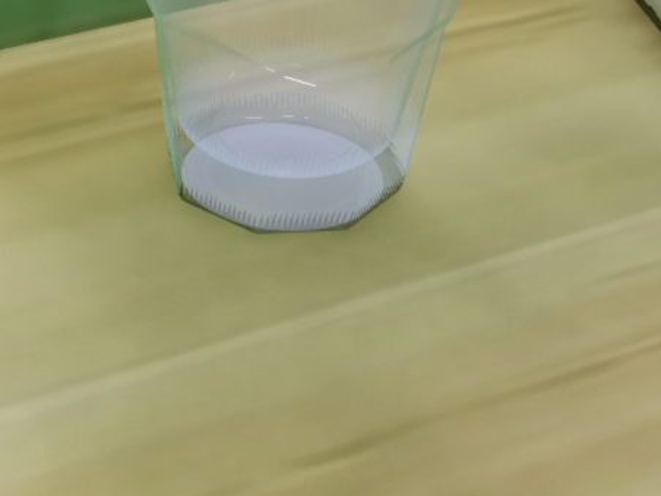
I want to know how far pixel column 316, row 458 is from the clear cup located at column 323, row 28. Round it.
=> 10 cm.
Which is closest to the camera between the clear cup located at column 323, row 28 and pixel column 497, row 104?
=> The clear cup located at column 323, row 28.
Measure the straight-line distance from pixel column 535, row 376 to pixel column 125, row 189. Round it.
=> 12 cm.
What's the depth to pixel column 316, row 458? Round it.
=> 43 cm.
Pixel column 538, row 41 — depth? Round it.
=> 60 cm.
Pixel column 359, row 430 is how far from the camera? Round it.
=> 44 cm.
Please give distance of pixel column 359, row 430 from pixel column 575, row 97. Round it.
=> 17 cm.
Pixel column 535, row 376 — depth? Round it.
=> 46 cm.
